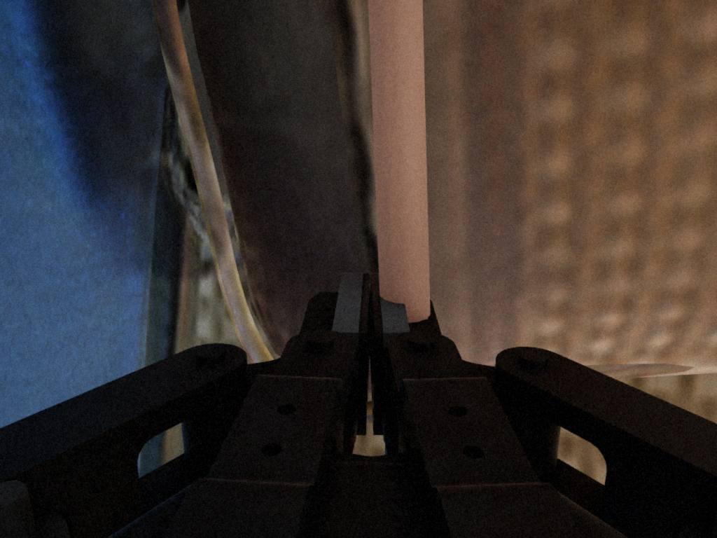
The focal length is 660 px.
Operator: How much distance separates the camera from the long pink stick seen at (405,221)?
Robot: The depth is 133 mm.
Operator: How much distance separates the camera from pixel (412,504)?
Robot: The depth is 78 mm.
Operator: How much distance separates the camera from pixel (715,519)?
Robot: The depth is 82 mm.
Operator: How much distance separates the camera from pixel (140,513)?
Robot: The depth is 98 mm.
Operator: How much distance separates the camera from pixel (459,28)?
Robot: The depth is 140 mm.
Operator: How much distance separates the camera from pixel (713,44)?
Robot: The depth is 132 mm.
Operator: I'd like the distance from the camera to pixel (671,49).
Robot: Maybe 134 mm.
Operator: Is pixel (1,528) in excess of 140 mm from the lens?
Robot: No
